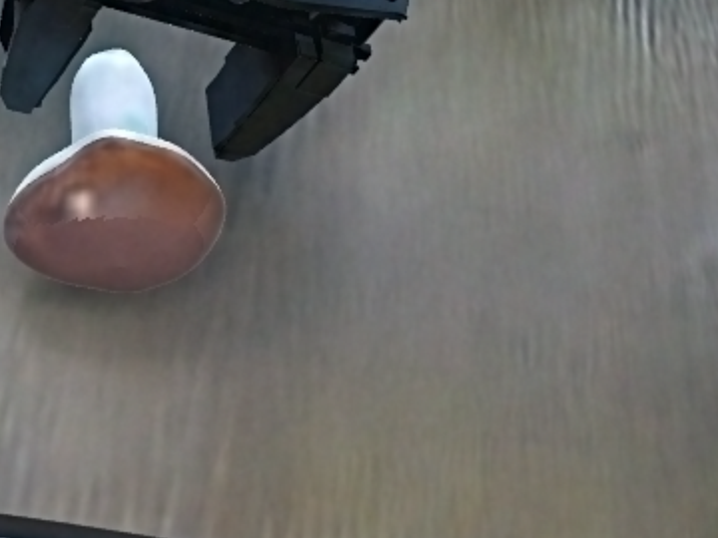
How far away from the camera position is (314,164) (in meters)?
0.40

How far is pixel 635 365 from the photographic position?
0.38 metres

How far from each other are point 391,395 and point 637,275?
0.09 metres

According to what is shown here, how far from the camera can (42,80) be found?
13.36 inches

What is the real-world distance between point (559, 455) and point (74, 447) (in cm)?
12.6

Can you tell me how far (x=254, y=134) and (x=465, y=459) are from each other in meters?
0.10

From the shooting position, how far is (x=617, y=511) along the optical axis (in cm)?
35.8

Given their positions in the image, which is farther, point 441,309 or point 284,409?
point 441,309

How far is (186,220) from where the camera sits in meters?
0.34

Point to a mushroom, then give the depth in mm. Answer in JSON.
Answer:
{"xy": [154, 214], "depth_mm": 337}

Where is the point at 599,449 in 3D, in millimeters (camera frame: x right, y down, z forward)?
(64, 48, 367)

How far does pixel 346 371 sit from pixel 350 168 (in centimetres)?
6.9

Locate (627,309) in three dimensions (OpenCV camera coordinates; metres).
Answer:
(0.077, 0.012, 0.394)

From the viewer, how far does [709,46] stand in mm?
459

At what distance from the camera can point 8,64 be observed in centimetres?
33.2

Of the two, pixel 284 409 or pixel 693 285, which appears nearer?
pixel 284 409

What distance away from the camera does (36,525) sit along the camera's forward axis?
1.088 feet
